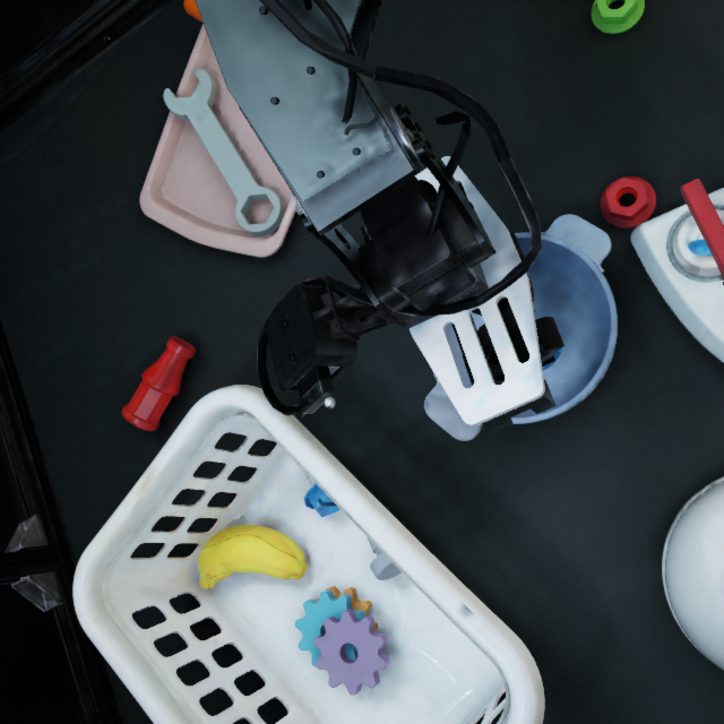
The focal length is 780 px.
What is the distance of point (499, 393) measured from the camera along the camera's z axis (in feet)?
1.234

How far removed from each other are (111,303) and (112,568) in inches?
9.83

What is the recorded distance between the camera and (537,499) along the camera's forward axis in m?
0.520

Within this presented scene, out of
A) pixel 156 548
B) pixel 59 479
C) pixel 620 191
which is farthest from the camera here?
pixel 59 479

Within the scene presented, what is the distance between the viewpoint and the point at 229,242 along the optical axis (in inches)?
24.70

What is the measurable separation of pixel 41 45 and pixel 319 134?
564 mm

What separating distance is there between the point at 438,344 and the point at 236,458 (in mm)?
210

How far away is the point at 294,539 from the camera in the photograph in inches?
22.84

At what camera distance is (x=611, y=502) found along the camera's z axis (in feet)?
1.647

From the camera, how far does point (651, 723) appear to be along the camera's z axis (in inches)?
18.81

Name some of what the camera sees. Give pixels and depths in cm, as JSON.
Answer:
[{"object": "toy wrench", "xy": [236, 181], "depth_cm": 62.5}, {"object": "red toy bottle", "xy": [151, 394], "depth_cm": 62.0}, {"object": "green hexagonal ring", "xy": [606, 20], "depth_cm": 53.3}, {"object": "red hexagonal ring", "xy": [610, 207], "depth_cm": 51.2}, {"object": "yellow banana", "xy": [244, 540], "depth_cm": 56.2}]

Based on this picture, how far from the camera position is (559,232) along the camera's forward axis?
0.482 m

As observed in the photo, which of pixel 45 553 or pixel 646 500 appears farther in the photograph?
pixel 45 553

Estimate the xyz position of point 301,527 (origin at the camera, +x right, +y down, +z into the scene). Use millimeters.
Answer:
(-45, 123, 579)

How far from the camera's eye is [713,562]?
41.7cm

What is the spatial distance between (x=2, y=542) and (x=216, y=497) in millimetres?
185

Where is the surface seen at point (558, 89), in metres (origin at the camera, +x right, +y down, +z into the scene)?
(0.138, -0.191, 0.549)

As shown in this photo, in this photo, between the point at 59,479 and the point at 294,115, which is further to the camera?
the point at 59,479
